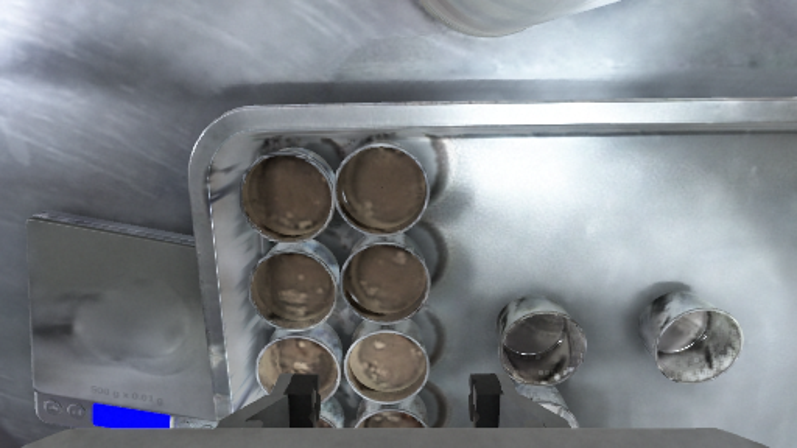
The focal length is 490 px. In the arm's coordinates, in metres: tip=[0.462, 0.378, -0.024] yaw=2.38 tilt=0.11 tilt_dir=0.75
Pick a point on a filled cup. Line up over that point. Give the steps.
Filled cup: pixel (389, 350)
Going straight down, the gripper lands at: (396, 323)
Error right in the picture ~ -0.003 m
Error up in the picture ~ -0.020 m
Picture right, in the arm's axes = (cos(yaw), sin(yaw)) = (cos(2.38), sin(2.38)) = (-0.724, 0.690)
Picture up, in the arm's axes = (-sin(yaw), cos(yaw)) = (-0.690, -0.724)
Move = error right * picture right + error up * picture up = -0.003 * (-0.724, 0.690) + (-0.020) * (-0.690, -0.724) = (0.016, 0.012) m
Goal = tip + move = (0.462, 0.378) + (0.016, 0.012) = (0.478, 0.390) m
Length of the move = sqrt(0.016**2 + 0.012**2) = 0.02000 m
Lined up before the move (within 0.02 m)? 0.02000 >= 0.02, so no
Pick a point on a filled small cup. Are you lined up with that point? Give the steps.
Filled small cup: pixel (299, 209)
Going straight down, the gripper lands at: (396, 323)
Error right in the picture ~ -0.045 m
Error up in the picture ~ 0.054 m
Picture right, in the arm's axes = (cos(yaw), sin(yaw)) = (cos(2.38), sin(2.38)) = (-0.724, 0.690)
Picture up, in the arm's axes = (-sin(yaw), cos(yaw)) = (-0.690, -0.724)
Move = error right * picture right + error up * picture up = -0.045 * (-0.724, 0.690) + 0.054 * (-0.690, -0.724) = (-0.005, -0.070) m
Goal = tip + move = (0.462, 0.378) + (-0.005, -0.070) = (0.457, 0.308) m
Length of the move = sqrt((-0.005)**2 + (-0.070)**2) = 0.070 m
Lined up (within 0.02 m)? 0.070 >= 0.02, so no
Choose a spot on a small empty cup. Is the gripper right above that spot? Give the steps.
Small empty cup: pixel (691, 322)
Going straight down, the gripper lands at: (396, 323)
Error right in the picture ~ 0.157 m
Error up in the picture ~ -0.012 m
Picture right, in the arm's axes = (cos(yaw), sin(yaw)) = (cos(2.38), sin(2.38)) = (-0.724, 0.690)
Picture up, in the arm's axes = (-sin(yaw), cos(yaw)) = (-0.690, -0.724)
Move = error right * picture right + error up * picture up = 0.157 * (-0.724, 0.690) + (-0.012) * (-0.690, -0.724) = (-0.105, 0.117) m
Goal = tip + move = (0.462, 0.378) + (-0.105, 0.117) = (0.357, 0.495) m
Length of the move = sqrt((-0.105)**2 + 0.117**2) = 0.157 m
Lined up (within 0.02 m)? 0.157 >= 0.02, so no
